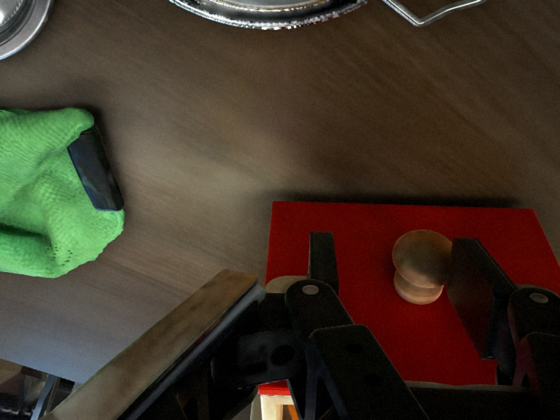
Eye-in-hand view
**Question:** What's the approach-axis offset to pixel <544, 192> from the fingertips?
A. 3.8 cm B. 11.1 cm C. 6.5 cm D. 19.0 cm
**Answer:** C

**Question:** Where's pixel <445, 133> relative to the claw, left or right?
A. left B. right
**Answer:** B

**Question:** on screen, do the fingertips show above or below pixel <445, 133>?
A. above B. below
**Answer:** B

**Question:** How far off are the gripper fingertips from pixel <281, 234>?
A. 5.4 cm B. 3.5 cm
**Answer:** A

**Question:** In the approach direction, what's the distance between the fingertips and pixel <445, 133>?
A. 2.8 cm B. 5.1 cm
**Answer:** B

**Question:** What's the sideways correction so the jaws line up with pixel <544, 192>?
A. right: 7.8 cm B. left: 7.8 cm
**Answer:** A

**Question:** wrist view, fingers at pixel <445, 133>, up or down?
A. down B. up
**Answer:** B

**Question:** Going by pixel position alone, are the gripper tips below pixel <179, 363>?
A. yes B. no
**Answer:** B

